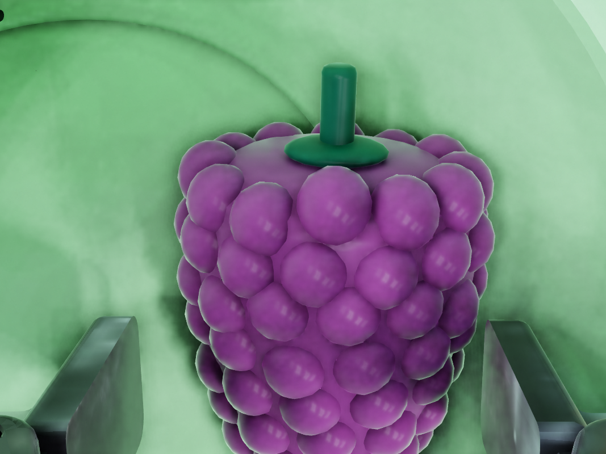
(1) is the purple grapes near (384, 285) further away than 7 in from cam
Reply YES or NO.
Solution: NO
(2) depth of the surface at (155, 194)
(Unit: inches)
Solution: Roughly 5.5 in.
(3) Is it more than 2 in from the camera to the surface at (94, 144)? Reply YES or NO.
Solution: YES
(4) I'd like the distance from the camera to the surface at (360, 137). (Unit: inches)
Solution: The camera is 4.9 in from the surface at (360, 137).
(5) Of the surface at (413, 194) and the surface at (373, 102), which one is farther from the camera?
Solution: The surface at (373, 102), it's more distant.
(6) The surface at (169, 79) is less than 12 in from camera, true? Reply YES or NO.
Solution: YES
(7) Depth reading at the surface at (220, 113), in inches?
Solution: It's 5.5 in away.
